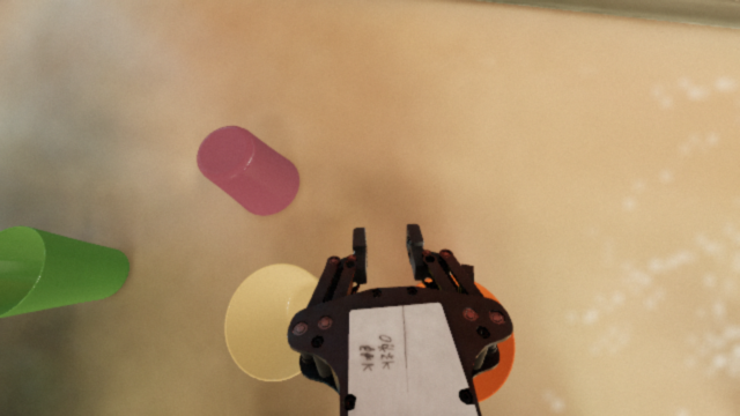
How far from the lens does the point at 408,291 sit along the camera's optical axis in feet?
0.376

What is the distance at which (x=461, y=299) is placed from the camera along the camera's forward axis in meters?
0.109

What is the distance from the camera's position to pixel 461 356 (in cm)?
9.0

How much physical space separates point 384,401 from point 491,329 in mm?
48

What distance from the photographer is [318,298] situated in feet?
0.388

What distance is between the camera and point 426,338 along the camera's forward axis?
3.78 inches

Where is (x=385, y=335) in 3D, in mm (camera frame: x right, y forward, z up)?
(6, 98, -50)

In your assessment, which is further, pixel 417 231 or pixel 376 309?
pixel 417 231

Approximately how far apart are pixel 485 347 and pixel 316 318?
67mm

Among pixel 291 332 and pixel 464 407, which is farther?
pixel 291 332

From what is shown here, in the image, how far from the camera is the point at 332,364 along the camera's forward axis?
0.090 meters

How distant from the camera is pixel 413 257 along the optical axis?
0.465 feet

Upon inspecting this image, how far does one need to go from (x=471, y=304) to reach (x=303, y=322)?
0.072 m

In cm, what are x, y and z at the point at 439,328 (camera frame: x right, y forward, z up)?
(2.8, 9.9, -4.8)

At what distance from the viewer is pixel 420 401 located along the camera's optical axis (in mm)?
79

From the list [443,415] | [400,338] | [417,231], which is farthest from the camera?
[417,231]
